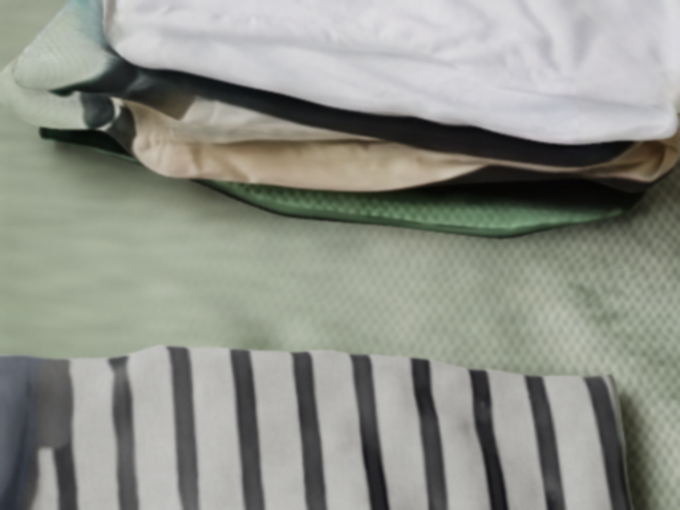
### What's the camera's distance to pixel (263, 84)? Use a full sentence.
The distance between the lens and pixel (263, 84) is 1.26 m.

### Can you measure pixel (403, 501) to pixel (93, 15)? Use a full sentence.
The distance from pixel (403, 501) to pixel (93, 15) is 0.35 m.

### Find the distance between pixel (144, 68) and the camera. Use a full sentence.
In this image, the depth of pixel (144, 68) is roughly 1.27 m.

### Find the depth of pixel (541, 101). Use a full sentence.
The photo places pixel (541, 101) at a depth of 1.25 m.

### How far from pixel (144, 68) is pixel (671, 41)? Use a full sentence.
The distance from pixel (671, 41) to pixel (144, 68) is 0.30 m.

